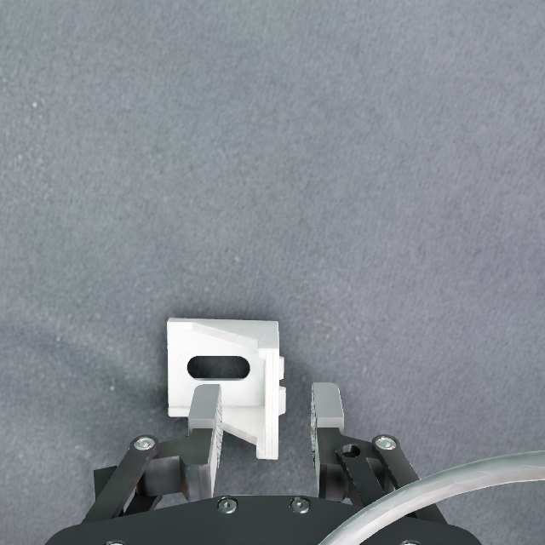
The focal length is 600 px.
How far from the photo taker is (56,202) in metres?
0.21

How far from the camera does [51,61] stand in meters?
0.20

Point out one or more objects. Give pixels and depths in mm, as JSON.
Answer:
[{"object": "silver angle bracket", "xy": [261, 396], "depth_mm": 216}]

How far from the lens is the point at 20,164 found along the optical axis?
0.690ft

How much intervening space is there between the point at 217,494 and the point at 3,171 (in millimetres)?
141

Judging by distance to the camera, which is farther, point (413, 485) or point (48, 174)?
point (48, 174)

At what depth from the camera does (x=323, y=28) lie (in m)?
0.20

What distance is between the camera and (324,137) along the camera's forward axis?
0.683 feet

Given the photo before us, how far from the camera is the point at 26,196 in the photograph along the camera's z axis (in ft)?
0.69

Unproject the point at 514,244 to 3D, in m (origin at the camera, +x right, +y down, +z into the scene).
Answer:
(0.086, -0.010, 0.213)

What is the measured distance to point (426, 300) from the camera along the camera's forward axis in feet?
0.71

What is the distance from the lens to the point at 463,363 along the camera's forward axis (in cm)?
22.0

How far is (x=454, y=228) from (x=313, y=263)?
2.01 inches

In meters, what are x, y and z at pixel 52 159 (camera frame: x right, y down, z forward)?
(-0.077, -0.039, 0.210)

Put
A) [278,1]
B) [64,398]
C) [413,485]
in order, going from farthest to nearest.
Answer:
[64,398] → [278,1] → [413,485]

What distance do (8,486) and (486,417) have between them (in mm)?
182

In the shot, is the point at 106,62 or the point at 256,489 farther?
the point at 256,489

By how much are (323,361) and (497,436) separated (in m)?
0.07
